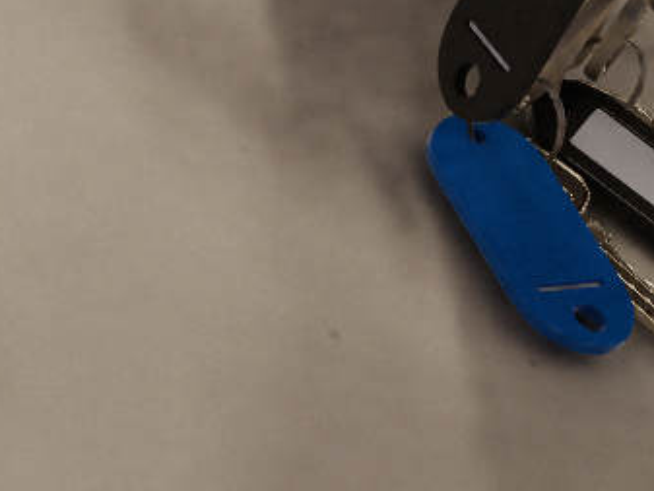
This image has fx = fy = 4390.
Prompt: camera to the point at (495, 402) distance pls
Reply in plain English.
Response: From where the picture was taken, the point at (495, 402) is about 671 mm away.

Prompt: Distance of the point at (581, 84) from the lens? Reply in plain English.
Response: The distance between the lens and the point at (581, 84) is 734 mm.

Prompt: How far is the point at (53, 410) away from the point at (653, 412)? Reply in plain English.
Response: The Euclidean distance from the point at (53, 410) to the point at (653, 412) measures 112 mm.

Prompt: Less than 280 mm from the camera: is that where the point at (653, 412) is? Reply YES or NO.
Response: NO

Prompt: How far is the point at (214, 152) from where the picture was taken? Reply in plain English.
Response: The point at (214, 152) lies at roughly 683 mm from the camera.

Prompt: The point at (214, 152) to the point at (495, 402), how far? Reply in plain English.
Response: Measured point to point, the point at (214, 152) and the point at (495, 402) are 59 mm apart.

